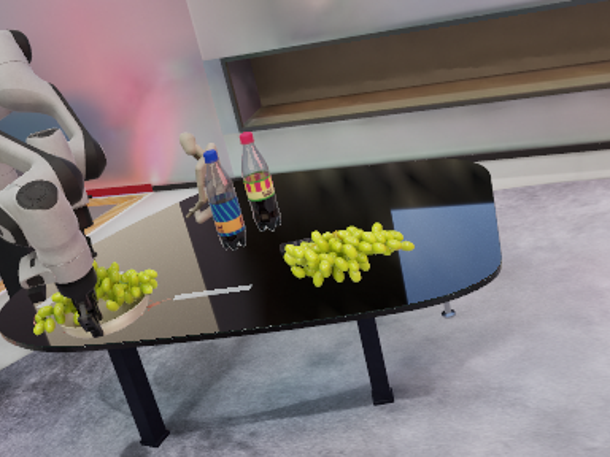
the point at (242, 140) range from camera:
1.74 m
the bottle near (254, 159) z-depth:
1.75 m
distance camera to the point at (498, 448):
1.57 m
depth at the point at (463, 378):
1.79 m
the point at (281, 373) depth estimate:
1.96 m
